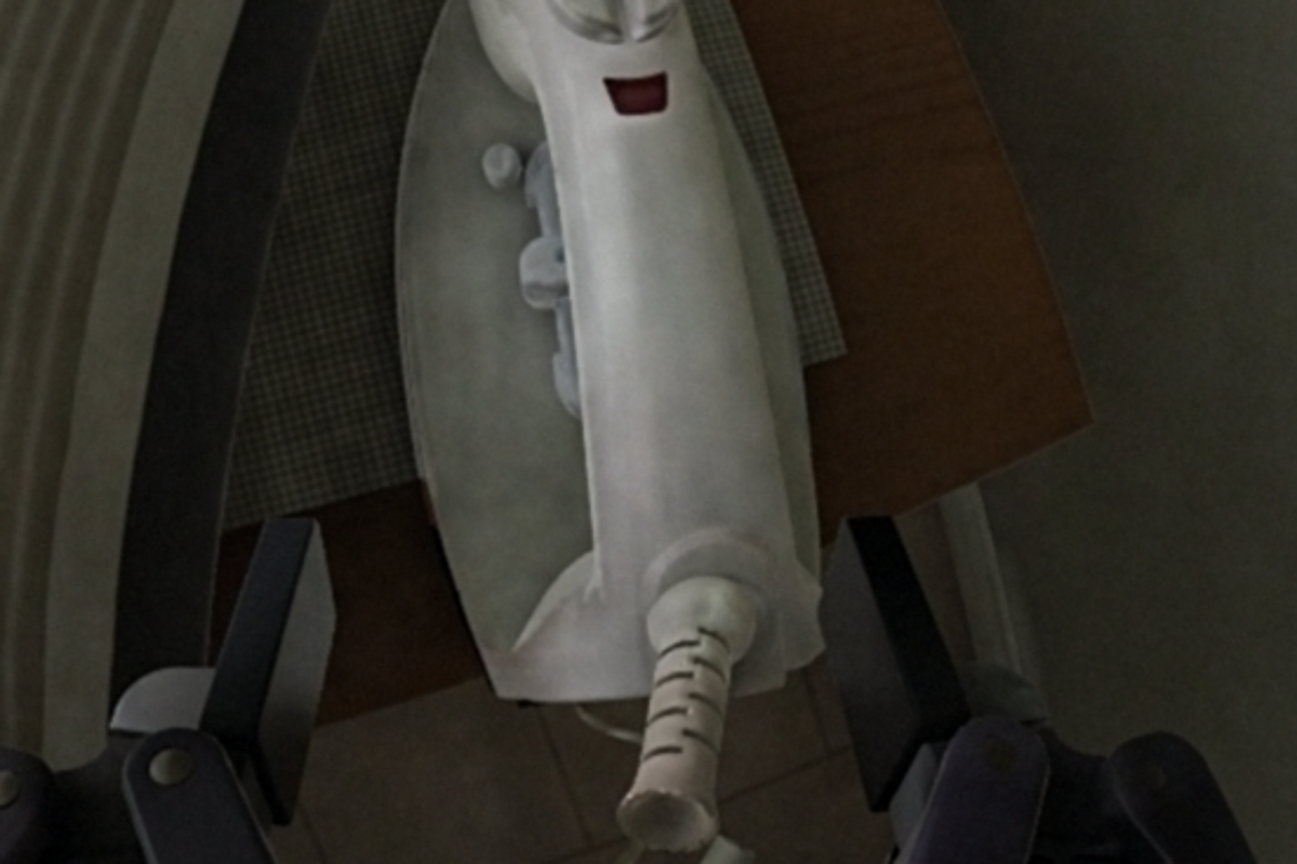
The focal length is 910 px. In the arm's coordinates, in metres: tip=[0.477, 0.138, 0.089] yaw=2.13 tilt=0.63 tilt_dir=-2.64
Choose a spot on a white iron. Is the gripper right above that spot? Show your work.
White iron: pixel (606, 417)
Where the gripper would land: (542, 492)
Gap right in the picture ≈ 0.008 m
Gap up in the picture ≈ 0.018 m
Picture right, in the arm's axes = (cos(yaw), sin(yaw)) = (cos(2.13), sin(2.13)) = (-0.531, 0.848)
Picture up, in the arm's axes = (-sin(yaw), cos(yaw)) = (-0.848, -0.531)
Move = gap right × picture right + gap up × picture up = 0.008 × (-0.531, 0.848) + 0.018 × (-0.848, -0.531) = (-0.020, -0.003) m
Target = tip + move = (0.477, 0.138) + (-0.020, -0.003) = (0.457, 0.135) m
Length of the move = √((-0.020)² + (-0.003)²) = 0.02022 m
Lined up (within 0.02 m)? 0.02022 ≥ 0.02, so no
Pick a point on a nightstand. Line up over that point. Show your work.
Nightstand: pixel (813, 31)
Where the gripper would land: (542, 492)
Gap right in the picture ≈ 0.101 m
Gap up in the picture ≈ 0.155 m
Picture right, in the arm's axes = (cos(yaw), sin(yaw)) = (cos(2.13), sin(2.13)) = (-0.531, 0.848)
Picture up, in the arm's axes = (-sin(yaw), cos(yaw)) = (-0.848, -0.531)
Move = gap right × picture right + gap up × picture up = 0.101 × (-0.531, 0.848) + 0.155 × (-0.848, -0.531) = (-0.185, 0.003) m
Target = tip + move = (0.477, 0.138) + (-0.185, 0.003) = (0.292, 0.141) m
Length of the move = √((-0.185)² + 0.003²) = 0.185 m
Lined up before moving (within 0.02 m)? 0.185 ≥ 0.02, so no
